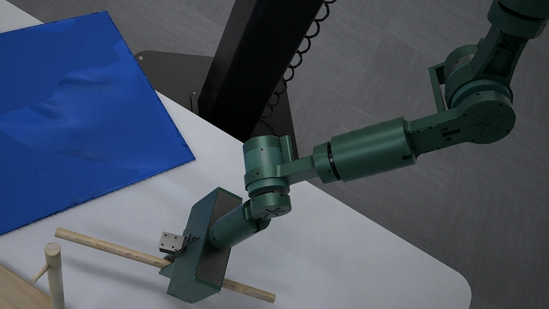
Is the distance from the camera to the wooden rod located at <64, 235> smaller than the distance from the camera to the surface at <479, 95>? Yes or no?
No

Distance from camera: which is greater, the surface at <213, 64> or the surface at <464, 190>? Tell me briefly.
That would be the surface at <464, 190>.

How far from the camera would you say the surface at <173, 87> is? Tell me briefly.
Somewhere near 1.68 meters.

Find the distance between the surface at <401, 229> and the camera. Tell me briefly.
Depth: 2.16 meters.

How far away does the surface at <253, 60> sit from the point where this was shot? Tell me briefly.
It's 1.35 meters away.

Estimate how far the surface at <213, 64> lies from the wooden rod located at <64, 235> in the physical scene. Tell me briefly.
They're about 0.71 meters apart.

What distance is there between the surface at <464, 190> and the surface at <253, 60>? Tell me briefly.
It comes to 1.35 meters.

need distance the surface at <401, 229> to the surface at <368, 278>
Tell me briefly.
Best guess: 1.05 meters.

